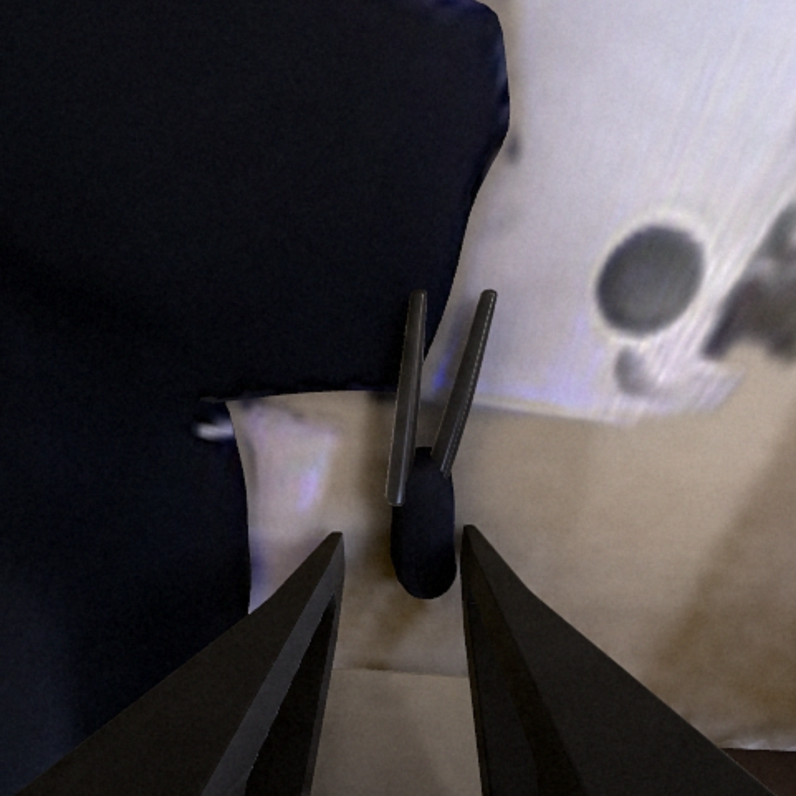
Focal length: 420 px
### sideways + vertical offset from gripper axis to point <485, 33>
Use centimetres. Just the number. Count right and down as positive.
[1.6, -10.7]

